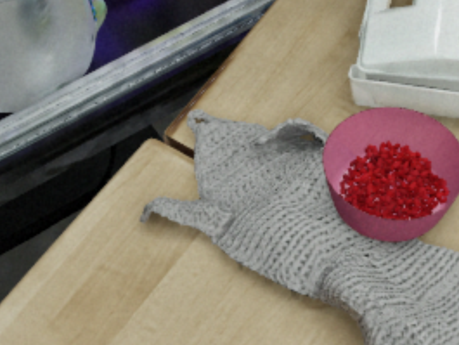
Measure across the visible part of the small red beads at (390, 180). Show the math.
Real size ≈ 8.3 cm
Endpoints: (351, 161), (437, 204)
Size in pixels = sqrt((437 - 351)^2 + (204 - 161)^2) = 96 px
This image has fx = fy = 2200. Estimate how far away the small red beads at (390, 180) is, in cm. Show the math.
Distance from the camera = focal length * real size / size in pixels = 2200 * 8.3 / 96 = 190.2 cm
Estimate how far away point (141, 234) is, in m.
1.81
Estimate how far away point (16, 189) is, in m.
2.02
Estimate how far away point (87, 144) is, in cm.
204.2
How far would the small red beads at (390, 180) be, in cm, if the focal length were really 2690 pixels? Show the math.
Distance from the camera = focal length * real size / size in pixels = 2690 * 8.3 / 96 = 232.6 cm
